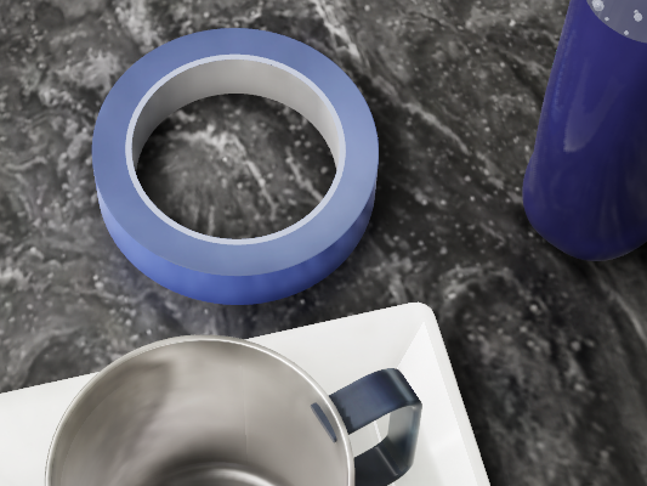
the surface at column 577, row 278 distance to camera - 68.5 centimeters.
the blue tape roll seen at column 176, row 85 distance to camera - 70.0 centimeters.
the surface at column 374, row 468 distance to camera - 60.5 centimeters.
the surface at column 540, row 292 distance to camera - 68.2 centimeters.
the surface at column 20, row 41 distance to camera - 72.8 centimeters.
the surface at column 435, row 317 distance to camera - 65.7 centimeters.
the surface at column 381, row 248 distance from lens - 68.9 centimeters.
